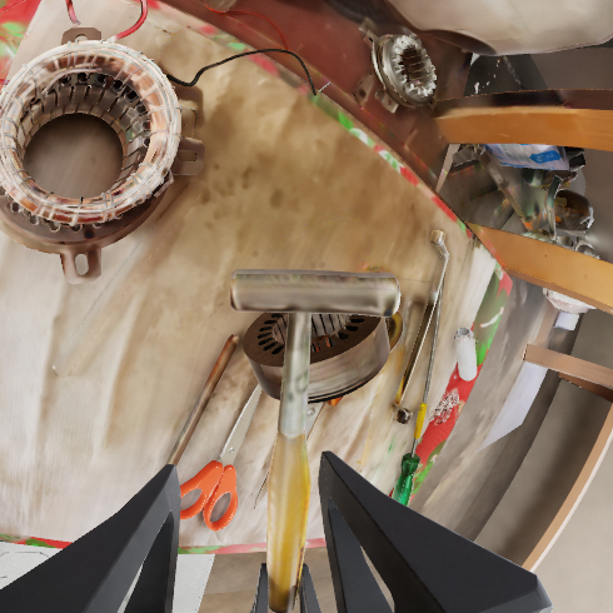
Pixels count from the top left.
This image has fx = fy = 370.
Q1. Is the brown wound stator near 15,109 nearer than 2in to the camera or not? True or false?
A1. false

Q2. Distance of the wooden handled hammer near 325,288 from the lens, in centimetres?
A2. 13.6cm

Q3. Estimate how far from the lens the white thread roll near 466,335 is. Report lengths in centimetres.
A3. 42.3cm

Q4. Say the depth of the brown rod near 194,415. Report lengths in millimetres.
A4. 257mm

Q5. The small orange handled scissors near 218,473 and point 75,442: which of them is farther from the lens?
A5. the small orange handled scissors near 218,473

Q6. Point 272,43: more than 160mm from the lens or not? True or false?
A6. true

